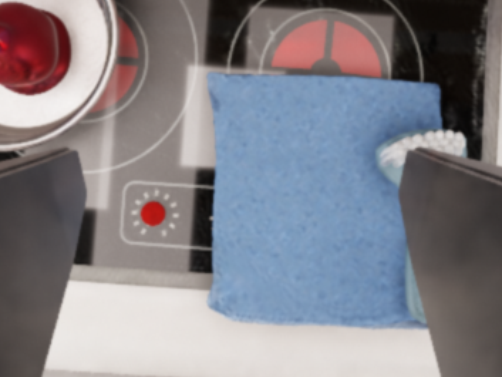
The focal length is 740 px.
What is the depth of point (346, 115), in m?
0.343
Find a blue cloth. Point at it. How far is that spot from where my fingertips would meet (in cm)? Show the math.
Where the fingertips would meet: at (242, 169), depth ≈ 12.4 cm
Blue cloth: at (302, 138), depth ≈ 34.2 cm
Ahead = object depth - fingertip depth = 34.2 - 12.4 = 21.8 cm
Right of the fingertips ≈ 2.6 cm
Down from the fingertips ≈ 0.9 cm
Total distance = sqrt(ahead^2 + right^2 + down^2) = sqrt(21.8^2 + 2.6^2 + 0.9^2) = 22.0 cm
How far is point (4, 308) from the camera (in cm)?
8.9
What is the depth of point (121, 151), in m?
0.347
